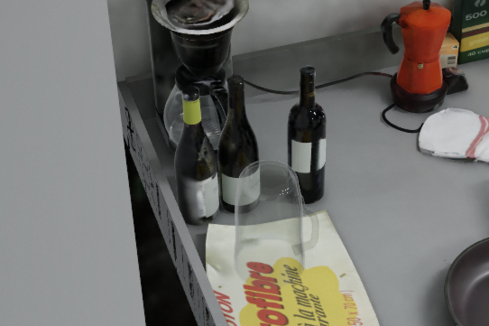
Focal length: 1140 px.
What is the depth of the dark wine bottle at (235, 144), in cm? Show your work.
Actual size ≈ 7.3 cm
Edge pixels: (218, 144), (257, 144)
Size in pixels = 257 - 218 = 39 px
Distance = focal length · actual size / size in pixels = 1140 · 7.3 / 39 = 213.4 cm
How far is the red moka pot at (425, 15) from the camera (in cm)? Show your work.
Actual size ≈ 19.4 cm
Edge pixels: (406, 90), (418, 1)
Size in pixels = √((418 - 406)² + (90 - 1)²) = 90 px
Distance = focal length · actual size / size in pixels = 1140 · 19.4 / 90 = 245.7 cm
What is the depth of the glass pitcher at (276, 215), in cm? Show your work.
Actual size ≈ 23.8 cm
Edge pixels: (275, 288), (277, 160)
Size in pixels = √((277 - 275)² + (288 - 160)²) = 128 px
Distance = focal length · actual size / size in pixels = 1140 · 23.8 / 128 = 212.0 cm
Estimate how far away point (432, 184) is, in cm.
228.7
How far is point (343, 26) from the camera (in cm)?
249.6
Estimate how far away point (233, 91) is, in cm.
204.4
